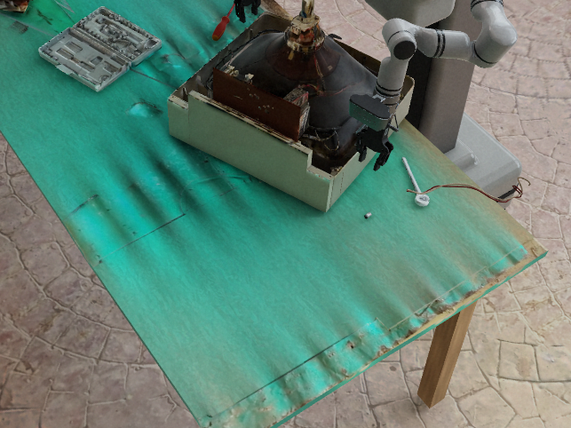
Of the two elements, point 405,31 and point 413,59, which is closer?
point 405,31

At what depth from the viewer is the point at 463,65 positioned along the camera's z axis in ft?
8.119

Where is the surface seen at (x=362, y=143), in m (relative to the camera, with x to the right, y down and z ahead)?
(0.179, -0.163, 1.964)

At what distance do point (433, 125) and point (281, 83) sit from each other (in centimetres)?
71.8

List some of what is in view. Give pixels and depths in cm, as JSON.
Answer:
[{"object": "grey socket case", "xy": [96, 53], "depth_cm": 240.6}]

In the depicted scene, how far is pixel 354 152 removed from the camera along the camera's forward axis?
2.133 metres

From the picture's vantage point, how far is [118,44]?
7.954 ft

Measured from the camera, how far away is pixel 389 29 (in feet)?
5.776

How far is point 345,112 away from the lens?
2.078m

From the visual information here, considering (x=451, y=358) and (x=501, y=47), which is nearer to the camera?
(x=501, y=47)

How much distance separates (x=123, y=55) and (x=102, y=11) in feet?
0.701

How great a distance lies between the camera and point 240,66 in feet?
7.084

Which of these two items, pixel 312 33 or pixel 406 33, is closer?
pixel 406 33

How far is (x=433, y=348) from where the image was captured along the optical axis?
94.08 inches

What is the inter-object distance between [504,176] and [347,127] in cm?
91.9

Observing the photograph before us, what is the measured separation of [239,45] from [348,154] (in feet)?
1.589

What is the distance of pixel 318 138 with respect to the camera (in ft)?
6.598

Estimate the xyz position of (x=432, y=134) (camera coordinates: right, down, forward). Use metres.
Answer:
(0.457, -0.248, 2.641)
